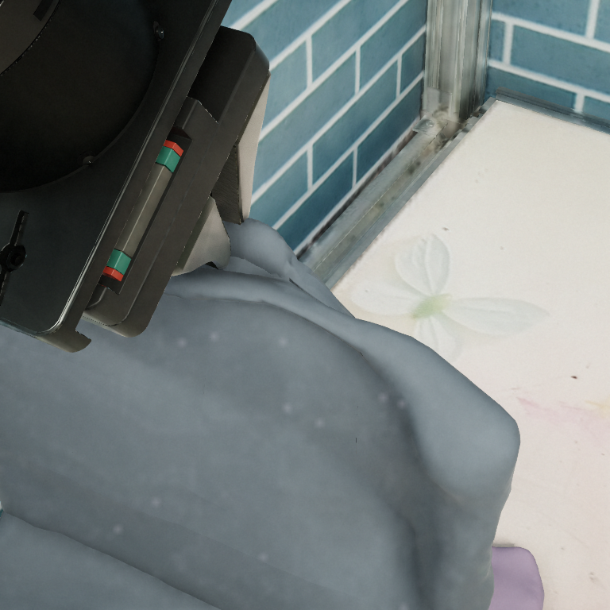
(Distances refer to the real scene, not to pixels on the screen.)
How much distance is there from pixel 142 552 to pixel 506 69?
551 mm

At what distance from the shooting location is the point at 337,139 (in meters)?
0.78

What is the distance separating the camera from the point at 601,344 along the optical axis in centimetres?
66.3

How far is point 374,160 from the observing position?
2.790ft

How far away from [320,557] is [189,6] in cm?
22.6

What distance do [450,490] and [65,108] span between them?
0.15 metres

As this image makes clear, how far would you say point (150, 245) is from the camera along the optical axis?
22.6cm

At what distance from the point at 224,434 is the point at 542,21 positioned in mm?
560

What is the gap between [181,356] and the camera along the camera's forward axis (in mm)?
354

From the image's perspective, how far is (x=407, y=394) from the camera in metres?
0.30

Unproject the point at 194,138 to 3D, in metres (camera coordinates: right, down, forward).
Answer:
(-0.022, -0.033, 0.227)

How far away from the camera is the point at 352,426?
13.17 inches

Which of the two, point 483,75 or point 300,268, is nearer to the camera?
point 300,268

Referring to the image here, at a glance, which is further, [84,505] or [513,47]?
[513,47]

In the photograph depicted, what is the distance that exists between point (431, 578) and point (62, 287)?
0.609 feet

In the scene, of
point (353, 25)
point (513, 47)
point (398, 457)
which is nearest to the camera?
point (398, 457)

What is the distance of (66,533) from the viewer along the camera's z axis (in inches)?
18.51

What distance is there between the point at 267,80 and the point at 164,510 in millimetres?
205

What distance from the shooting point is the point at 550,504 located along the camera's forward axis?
0.58 meters

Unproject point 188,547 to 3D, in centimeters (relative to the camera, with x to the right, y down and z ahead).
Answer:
(-4.4, 9.1, 42.4)

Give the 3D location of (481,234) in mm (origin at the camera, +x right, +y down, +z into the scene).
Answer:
(115, -46, 737)

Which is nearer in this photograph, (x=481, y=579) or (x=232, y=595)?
(x=481, y=579)

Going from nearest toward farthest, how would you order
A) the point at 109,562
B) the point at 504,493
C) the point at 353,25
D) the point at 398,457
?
the point at 504,493
the point at 398,457
the point at 109,562
the point at 353,25
